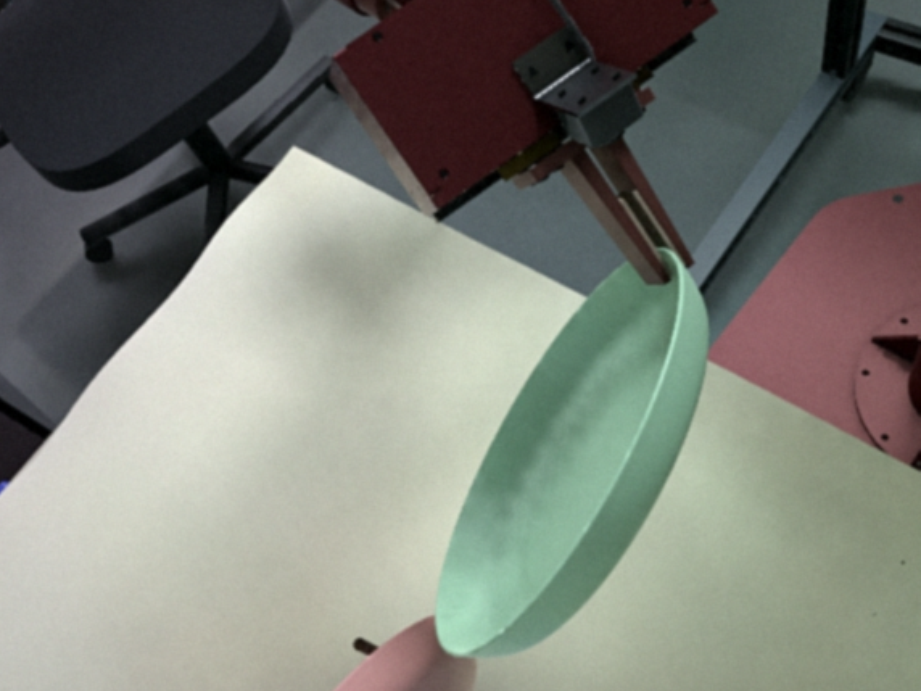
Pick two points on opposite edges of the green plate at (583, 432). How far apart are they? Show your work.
Real size ≈ 18.2 cm
Opposite edges: (474, 657), (684, 267)
Apparent size = √((684 − 474)² + (657 − 267)²) = 443 px
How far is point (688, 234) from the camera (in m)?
1.673
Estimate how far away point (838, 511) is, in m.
0.659
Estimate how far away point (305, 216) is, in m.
0.899
